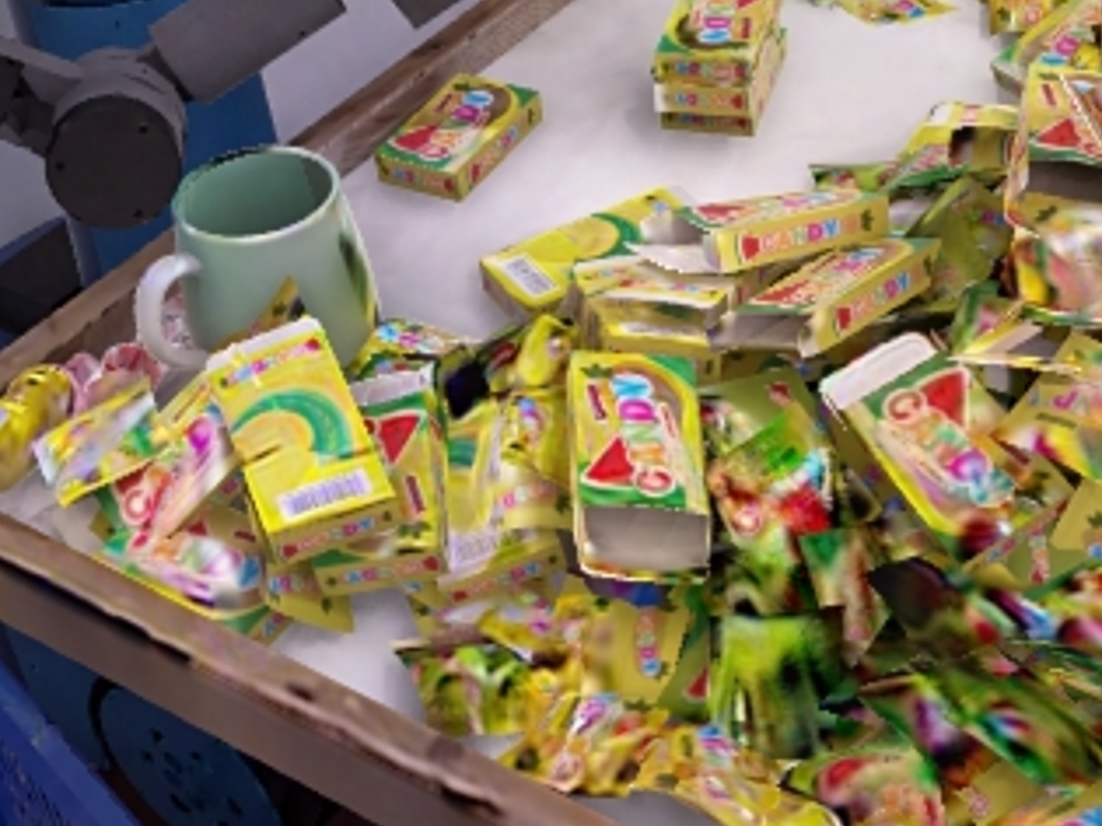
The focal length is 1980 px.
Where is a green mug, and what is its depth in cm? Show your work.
Position in the image: (253, 225)
Edge pixels: (175, 253), (370, 269)
Size in pixels = sqrt((370 - 175)^2 + (269 - 253)^2) = 196 px
Physical size: about 9.4 cm
Depth = focal length * physical size / size in pixels = 1980 * 9.4 / 196 = 95.0 cm
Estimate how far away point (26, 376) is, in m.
0.949
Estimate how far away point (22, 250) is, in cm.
170.3
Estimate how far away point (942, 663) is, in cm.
76.8
